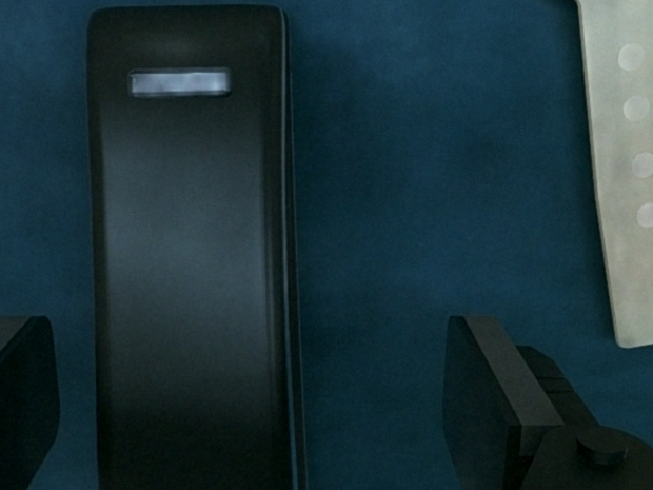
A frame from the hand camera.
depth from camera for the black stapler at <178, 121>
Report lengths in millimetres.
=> 104
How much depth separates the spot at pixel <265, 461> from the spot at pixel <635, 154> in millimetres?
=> 33
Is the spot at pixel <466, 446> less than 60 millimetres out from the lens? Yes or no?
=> No
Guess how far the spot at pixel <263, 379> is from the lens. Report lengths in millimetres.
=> 107
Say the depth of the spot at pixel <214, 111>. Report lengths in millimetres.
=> 104
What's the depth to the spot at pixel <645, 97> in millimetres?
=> 138
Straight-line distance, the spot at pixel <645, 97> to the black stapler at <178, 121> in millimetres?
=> 82
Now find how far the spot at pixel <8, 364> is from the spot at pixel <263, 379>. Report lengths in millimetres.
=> 35
